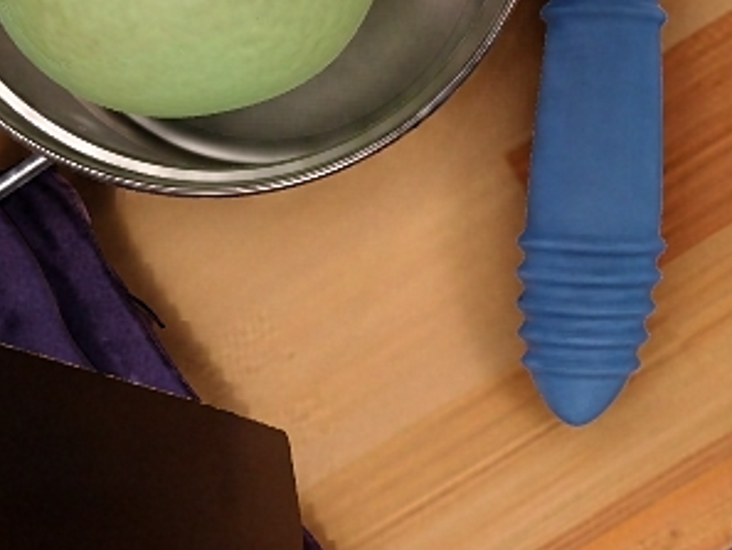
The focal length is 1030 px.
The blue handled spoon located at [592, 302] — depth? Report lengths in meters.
The camera is 0.160 m from the blue handled spoon located at [592, 302].

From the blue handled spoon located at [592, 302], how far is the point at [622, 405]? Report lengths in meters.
Close to 0.025 m.

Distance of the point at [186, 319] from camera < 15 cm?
no

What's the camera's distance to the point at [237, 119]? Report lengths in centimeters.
Around 18.5 cm.

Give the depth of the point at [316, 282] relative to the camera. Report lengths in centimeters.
Approximately 18.5 cm.

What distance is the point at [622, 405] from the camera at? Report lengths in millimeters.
Estimated at 174 mm.

